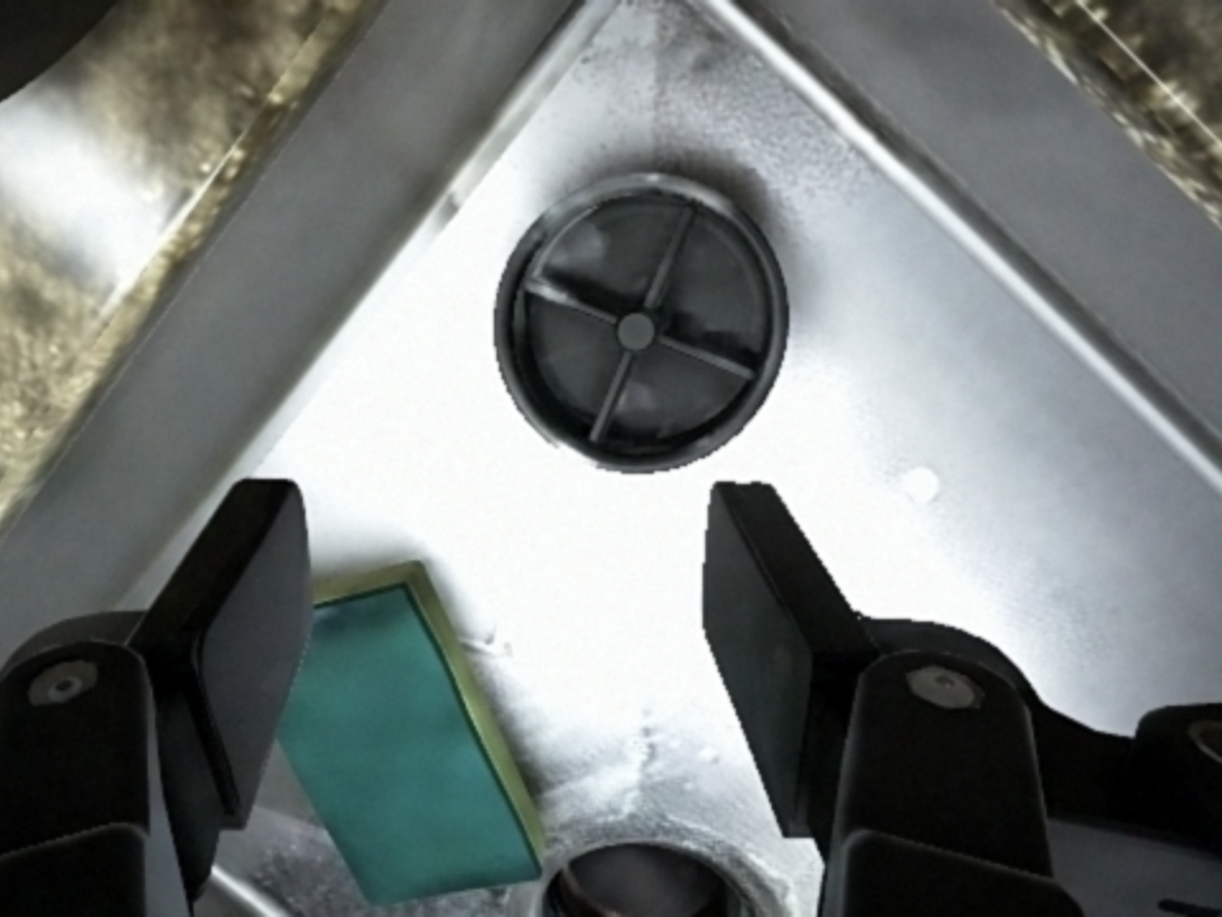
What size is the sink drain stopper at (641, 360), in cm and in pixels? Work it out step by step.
Physical span ≈ 8.8 cm
Edges: (641, 173), (641, 473)
Span in pixels = 473 − 173 = 300 px
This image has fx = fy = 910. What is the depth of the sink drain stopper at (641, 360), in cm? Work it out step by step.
Depth = focal length × physical span / span in pixels = 910 × 8.8 / 300 = 26.7 cm
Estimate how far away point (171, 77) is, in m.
0.142
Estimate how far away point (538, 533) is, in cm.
32.7
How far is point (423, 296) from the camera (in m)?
0.302
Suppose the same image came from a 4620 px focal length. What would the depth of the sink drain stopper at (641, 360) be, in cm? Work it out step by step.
Depth = focal length × physical span / span in pixels = 4620 × 8.8 / 300 = 135.5 cm
